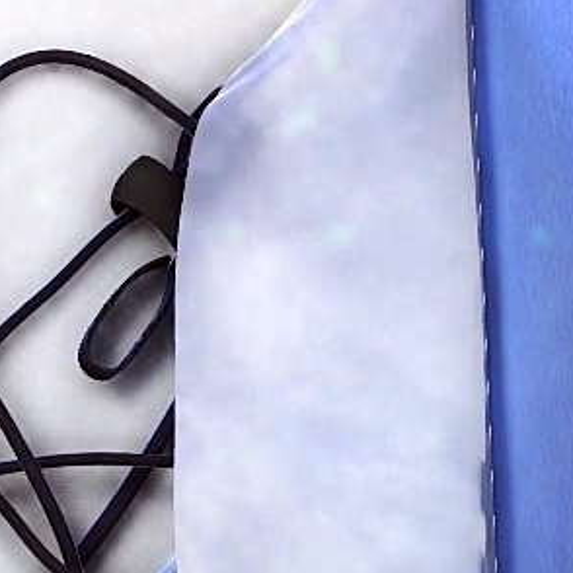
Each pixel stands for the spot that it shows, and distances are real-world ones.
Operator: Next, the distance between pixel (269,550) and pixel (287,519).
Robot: Approximately 1.0 centimetres.
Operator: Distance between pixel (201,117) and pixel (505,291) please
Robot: Approximately 12.1 centimetres.
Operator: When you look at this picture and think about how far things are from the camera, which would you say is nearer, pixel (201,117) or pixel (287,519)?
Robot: Pixel (287,519).
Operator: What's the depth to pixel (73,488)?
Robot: Approximately 63.8 centimetres.
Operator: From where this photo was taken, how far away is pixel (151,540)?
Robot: Approximately 63.1 centimetres.
